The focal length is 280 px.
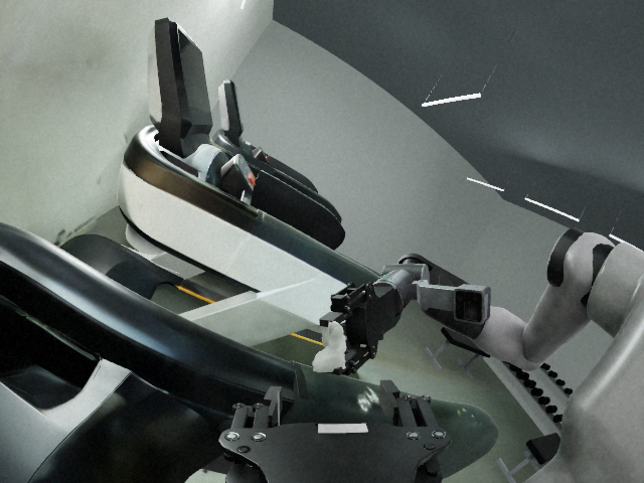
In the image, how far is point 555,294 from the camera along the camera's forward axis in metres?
0.273

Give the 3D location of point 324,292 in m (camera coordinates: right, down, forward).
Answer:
(0.008, 0.170, 0.936)

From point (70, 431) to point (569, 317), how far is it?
51.8 cm

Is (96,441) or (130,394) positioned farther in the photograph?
(130,394)

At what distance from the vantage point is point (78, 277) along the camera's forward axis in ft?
0.733

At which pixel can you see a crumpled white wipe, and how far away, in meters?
[330, 339], 0.234 meters

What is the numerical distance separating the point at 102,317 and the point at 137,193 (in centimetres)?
61.7

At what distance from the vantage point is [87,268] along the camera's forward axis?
24.0 centimetres

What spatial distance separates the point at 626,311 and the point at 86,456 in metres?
0.470

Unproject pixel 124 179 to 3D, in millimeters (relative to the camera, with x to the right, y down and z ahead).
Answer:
(-596, -187, 698)

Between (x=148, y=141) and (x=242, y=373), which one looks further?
(x=148, y=141)

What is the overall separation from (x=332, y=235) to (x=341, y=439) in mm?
1715

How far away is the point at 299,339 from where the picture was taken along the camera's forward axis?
1939mm

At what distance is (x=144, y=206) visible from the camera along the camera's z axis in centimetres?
71.4

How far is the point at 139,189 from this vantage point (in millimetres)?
693

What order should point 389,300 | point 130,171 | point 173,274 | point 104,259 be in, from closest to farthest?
point 389,300, point 130,171, point 104,259, point 173,274

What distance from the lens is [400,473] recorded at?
0.066 m

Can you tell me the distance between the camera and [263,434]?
91 millimetres
